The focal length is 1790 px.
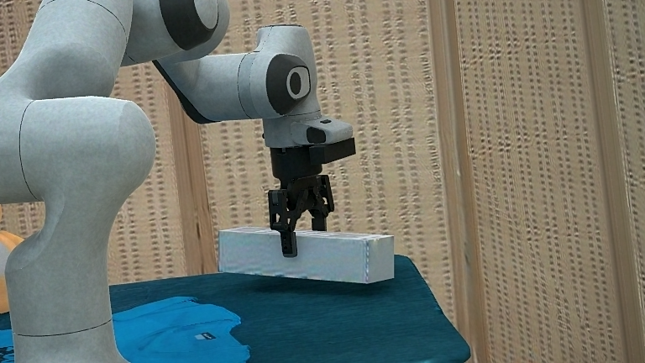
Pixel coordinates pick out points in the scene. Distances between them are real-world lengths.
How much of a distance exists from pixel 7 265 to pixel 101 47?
0.268 meters

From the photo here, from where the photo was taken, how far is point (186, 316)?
2565mm

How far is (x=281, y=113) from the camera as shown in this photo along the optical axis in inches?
100.32

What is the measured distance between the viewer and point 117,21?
2.051 meters

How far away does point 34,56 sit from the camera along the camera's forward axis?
197.4 cm

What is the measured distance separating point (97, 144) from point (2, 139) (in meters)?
0.105

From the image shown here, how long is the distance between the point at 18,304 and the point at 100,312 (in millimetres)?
89

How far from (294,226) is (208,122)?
0.658ft

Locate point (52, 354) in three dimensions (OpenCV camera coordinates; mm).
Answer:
(-289, 185, 1916)

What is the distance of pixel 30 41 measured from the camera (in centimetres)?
200.6

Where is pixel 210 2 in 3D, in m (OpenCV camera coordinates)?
(-0.136, -0.217, 2.167)

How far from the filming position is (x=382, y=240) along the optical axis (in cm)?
262.0

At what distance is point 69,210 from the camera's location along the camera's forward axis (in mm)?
1888

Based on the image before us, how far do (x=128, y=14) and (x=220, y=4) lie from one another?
27.8 cm

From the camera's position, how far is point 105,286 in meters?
1.950

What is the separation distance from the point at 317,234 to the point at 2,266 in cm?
48.5

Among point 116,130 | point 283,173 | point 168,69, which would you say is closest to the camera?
point 116,130

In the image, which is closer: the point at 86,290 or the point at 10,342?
the point at 86,290

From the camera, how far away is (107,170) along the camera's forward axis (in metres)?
1.877

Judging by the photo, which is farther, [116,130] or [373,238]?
[373,238]

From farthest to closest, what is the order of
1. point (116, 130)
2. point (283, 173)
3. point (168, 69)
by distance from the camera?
1. point (283, 173)
2. point (168, 69)
3. point (116, 130)

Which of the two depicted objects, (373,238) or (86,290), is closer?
(86,290)

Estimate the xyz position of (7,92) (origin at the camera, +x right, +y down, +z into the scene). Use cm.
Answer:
(-34.3, -9.6, 194.3)
